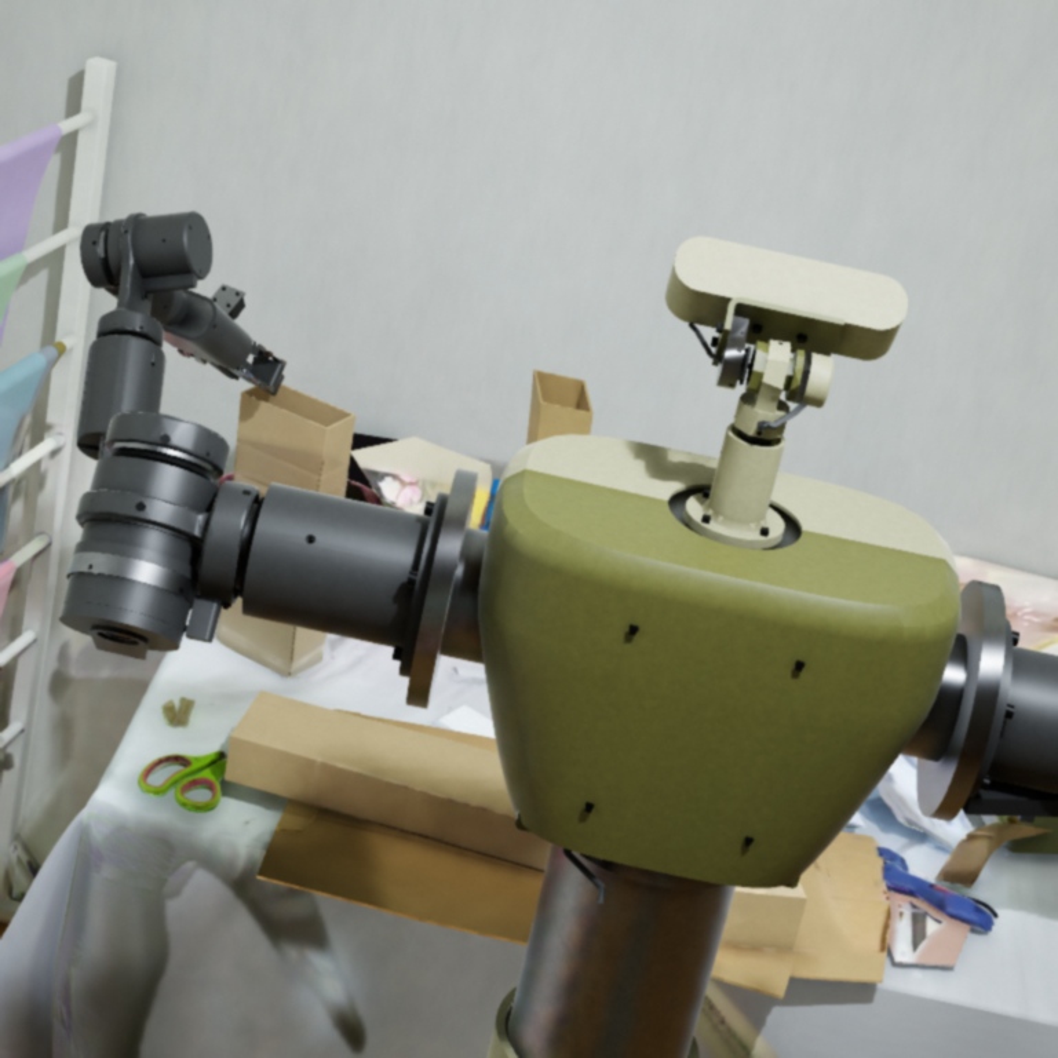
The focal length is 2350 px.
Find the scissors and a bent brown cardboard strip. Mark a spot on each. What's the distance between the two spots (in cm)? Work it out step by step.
Scissors: pixel (197, 769), depth ≈ 226.9 cm
Bent brown cardboard strip: pixel (988, 838), depth ≈ 239.8 cm
Offset in the image plane ≈ 79.4 cm
Depth offset = 239.8 - 226.9 = 12.9 cm
Total distance = √(offset in the image plane² + depth offset²) = √(79.4² + 12.9²) = 80.4 cm
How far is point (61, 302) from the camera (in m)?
2.786
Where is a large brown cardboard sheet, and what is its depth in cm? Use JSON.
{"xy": [437, 868], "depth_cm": 217.8}
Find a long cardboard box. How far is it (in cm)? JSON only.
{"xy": [437, 805], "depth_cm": 219.5}
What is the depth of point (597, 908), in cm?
164.6
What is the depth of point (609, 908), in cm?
164.1
